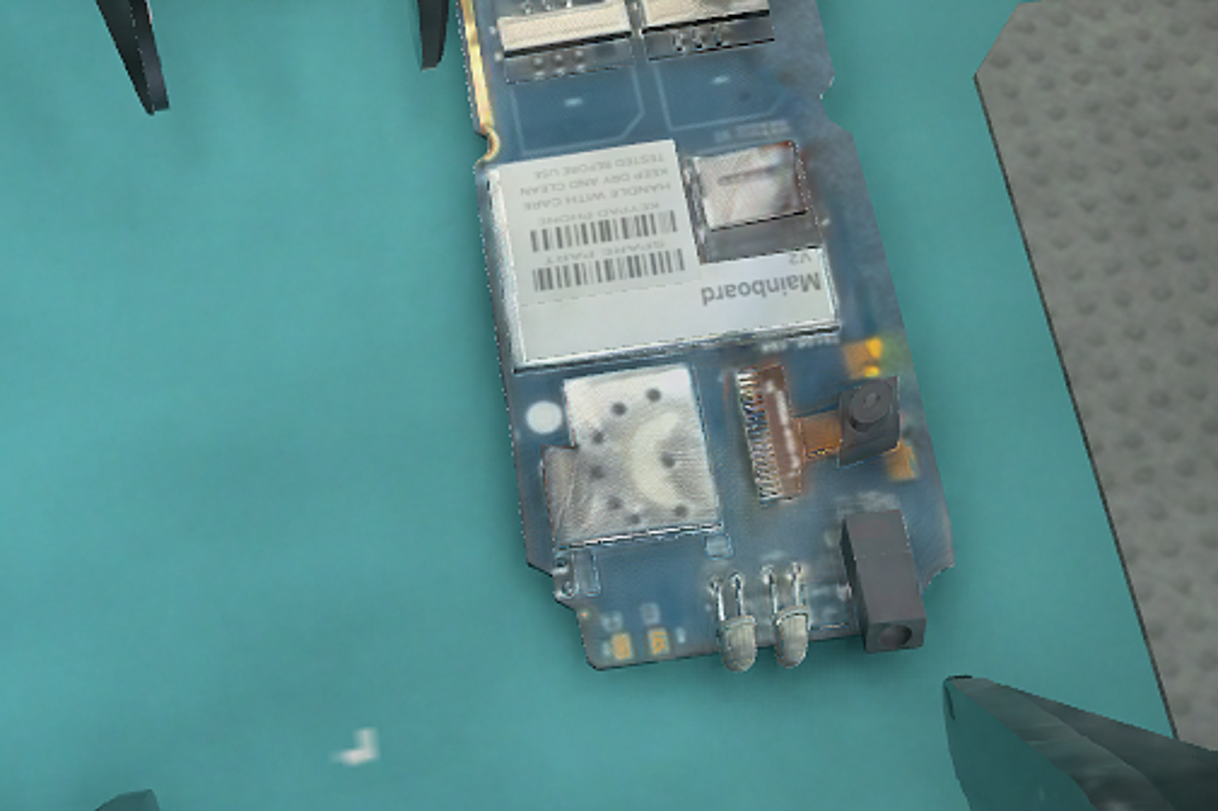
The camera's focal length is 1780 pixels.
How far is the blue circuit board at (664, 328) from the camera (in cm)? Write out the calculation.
Actual size ≈ 4.9 cm
Endpoints: (497, 352), (896, 296)
Apparent size = sqrt((896 - 497)^2 + (352 - 296)^2) = 403 px
Distance from the camera = focal length * actual size / apparent size = 1780 * 4.9 / 403 = 21.6 cm
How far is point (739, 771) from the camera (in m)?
0.201
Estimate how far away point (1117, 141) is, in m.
0.226
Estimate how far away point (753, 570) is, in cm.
20.8
